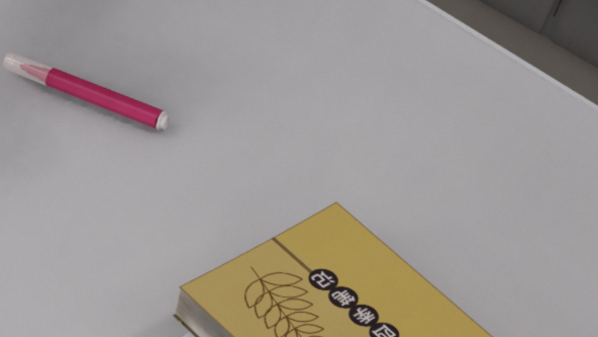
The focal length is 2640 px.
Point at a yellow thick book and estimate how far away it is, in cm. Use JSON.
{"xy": [364, 327], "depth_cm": 169.8}
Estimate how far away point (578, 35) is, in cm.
238.4
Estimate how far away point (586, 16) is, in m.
2.38
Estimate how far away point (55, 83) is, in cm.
190.7
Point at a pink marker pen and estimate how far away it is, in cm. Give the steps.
Location: (62, 79)
Opposite edges: (47, 75), (168, 123)
Span in pixels = sqrt((168 - 47)^2 + (123 - 75)^2) = 130 px
Actual span ≈ 9.7 cm
Distance from the camera = focal length * actual span / span in pixels = 2640 * 9.7 / 130 = 197.0 cm
